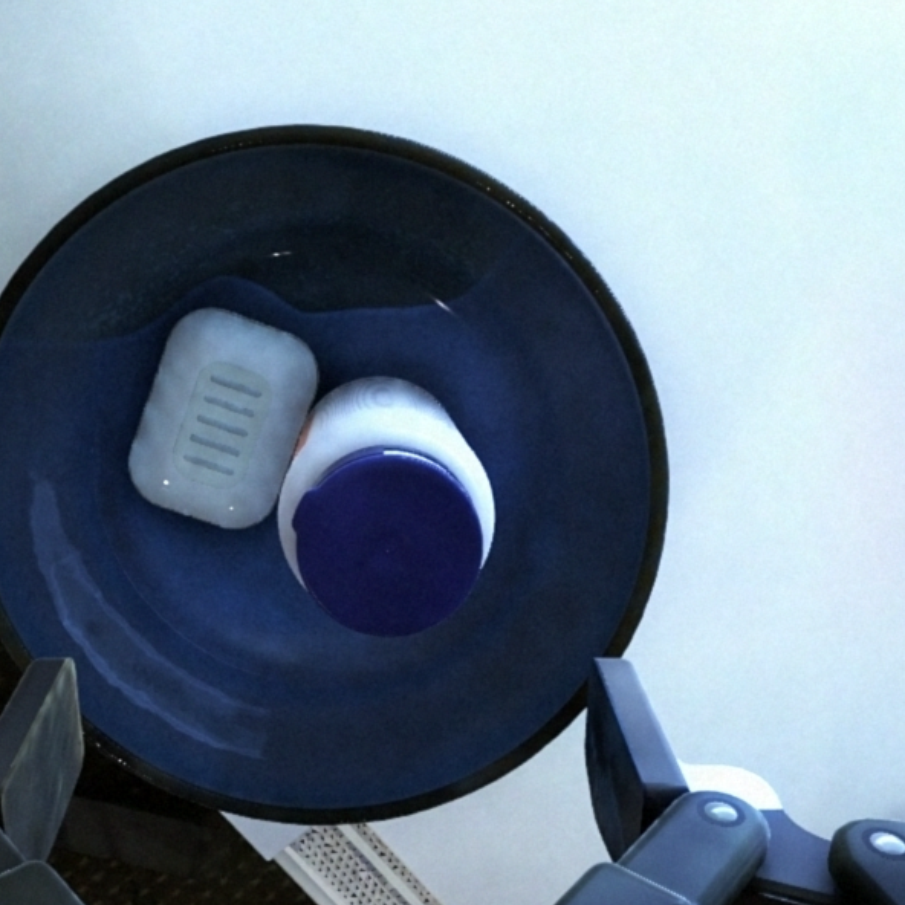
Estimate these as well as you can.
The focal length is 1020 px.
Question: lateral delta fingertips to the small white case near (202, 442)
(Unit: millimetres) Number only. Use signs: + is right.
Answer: -40

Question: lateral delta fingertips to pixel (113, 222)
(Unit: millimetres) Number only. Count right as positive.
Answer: -59

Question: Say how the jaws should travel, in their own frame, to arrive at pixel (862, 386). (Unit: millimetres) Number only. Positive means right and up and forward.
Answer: (164, 15, 148)

